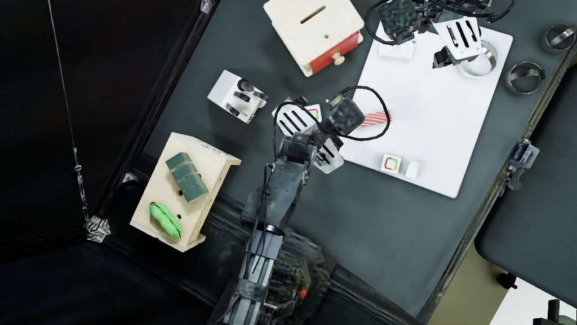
To pick up the biscuit cutter at x=540, y=78, how wide is it across?
=> About 6.9 cm
How far is the biscuit cutter at x=540, y=78 from the small biscuit cutter at x=568, y=35?
=> About 9.4 cm
